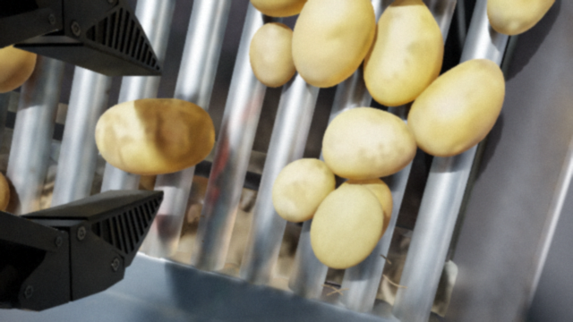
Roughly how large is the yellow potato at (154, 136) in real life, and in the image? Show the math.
Real span: about 6.6 cm
Opposite edges: (94, 136), (214, 136)
Span in pixels = 214 - 94 = 120 px
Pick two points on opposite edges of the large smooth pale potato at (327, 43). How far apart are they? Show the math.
Real span: about 3.8 cm
Opposite edges: (291, 43), (371, 43)
Span in pixels = 371 - 291 = 80 px
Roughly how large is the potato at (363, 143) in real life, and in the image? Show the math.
Real span: about 4.6 cm
Opposite edges: (322, 143), (416, 143)
Span in pixels = 416 - 322 = 94 px
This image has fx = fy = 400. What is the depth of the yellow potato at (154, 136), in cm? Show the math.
Distance = focal length * real span / span in pixels = 400 * 6.6 / 120 = 22.0 cm
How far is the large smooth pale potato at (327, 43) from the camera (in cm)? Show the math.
Distance = focal length * real span / span in pixels = 400 * 3.8 / 80 = 19.0 cm
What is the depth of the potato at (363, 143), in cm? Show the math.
Distance = focal length * real span / span in pixels = 400 * 4.6 / 94 = 19.6 cm
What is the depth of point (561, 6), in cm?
20.0
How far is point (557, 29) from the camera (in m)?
0.20
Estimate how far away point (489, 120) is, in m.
0.20
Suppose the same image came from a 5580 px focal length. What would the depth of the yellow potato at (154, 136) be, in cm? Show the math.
Distance = focal length * real span / span in pixels = 5580 * 6.6 / 120 = 306.9 cm
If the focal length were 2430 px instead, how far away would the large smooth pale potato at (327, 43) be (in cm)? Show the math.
Distance = focal length * real span / span in pixels = 2430 * 3.8 / 80 = 115.4 cm
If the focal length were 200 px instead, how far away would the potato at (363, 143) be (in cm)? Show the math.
Distance = focal length * real span / span in pixels = 200 * 4.6 / 94 = 9.8 cm
